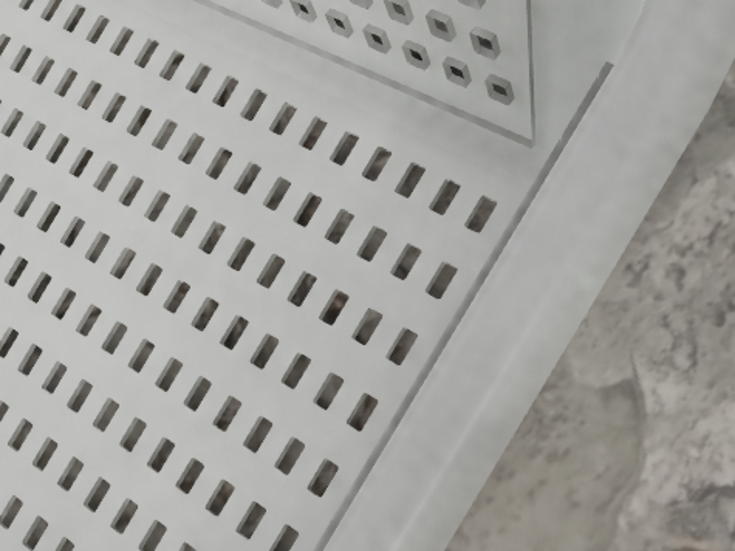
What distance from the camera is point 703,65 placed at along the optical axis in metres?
0.143

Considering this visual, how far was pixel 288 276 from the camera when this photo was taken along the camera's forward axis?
278 mm

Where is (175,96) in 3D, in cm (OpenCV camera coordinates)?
(-4.8, -4.4, 30.8)

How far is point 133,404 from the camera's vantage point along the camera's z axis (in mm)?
285

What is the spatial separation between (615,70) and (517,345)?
34 mm

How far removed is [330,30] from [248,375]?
78mm

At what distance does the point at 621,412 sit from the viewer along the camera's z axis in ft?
0.799

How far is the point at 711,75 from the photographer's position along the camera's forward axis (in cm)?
14.4

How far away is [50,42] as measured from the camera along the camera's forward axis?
1.086 feet

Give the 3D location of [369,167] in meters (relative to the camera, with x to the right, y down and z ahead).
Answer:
(0.000, -0.024, 0.280)

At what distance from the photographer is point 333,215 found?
0.914 feet

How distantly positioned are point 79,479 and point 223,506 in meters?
0.038

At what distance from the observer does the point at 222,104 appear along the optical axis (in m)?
0.307

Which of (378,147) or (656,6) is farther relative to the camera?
(378,147)

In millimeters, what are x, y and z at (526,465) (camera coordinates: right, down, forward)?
(32, 38, 248)

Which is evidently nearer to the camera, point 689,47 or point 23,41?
point 689,47

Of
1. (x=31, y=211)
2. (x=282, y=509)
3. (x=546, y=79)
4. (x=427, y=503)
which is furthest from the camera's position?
(x=31, y=211)

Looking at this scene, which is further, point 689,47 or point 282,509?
point 282,509

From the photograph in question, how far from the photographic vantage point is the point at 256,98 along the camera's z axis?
0.995ft

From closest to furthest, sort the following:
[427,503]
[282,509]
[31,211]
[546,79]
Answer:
[427,503] < [546,79] < [282,509] < [31,211]

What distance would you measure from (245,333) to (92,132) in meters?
0.075

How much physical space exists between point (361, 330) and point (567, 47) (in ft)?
0.271
